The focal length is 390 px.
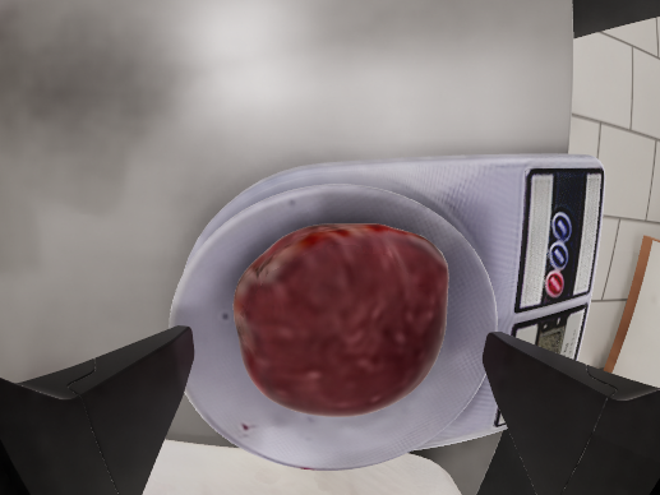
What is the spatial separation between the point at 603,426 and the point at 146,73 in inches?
8.01

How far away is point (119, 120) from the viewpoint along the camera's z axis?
0.158 meters

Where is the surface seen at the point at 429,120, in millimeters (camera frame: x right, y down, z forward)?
(45, -58, 167)

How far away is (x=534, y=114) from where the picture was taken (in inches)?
6.59

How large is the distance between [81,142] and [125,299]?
0.274 feet

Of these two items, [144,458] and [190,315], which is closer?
[144,458]

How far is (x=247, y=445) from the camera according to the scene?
0.544 feet

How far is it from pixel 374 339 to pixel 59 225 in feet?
0.561

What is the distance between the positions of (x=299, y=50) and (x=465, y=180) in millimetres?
90

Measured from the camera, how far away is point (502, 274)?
163 millimetres

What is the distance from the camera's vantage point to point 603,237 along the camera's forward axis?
3.740 feet

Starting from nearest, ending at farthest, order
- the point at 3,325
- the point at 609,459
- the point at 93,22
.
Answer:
the point at 609,459
the point at 93,22
the point at 3,325

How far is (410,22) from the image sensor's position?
0.503 ft

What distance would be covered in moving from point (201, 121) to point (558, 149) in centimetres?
17.6

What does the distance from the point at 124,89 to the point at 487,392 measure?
9.17 inches

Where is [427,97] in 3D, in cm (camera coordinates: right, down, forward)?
(4.4, -6.8, 16.4)

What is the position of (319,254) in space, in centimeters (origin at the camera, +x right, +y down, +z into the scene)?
(-0.3, 0.2, 10.7)

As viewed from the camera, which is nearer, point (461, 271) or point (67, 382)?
point (67, 382)

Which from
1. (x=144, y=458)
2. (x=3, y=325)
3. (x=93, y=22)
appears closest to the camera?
(x=144, y=458)

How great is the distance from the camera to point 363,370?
106 millimetres

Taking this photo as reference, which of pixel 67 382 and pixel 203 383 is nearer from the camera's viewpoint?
pixel 67 382

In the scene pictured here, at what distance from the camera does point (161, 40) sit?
0.149 m

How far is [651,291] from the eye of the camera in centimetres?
101.3
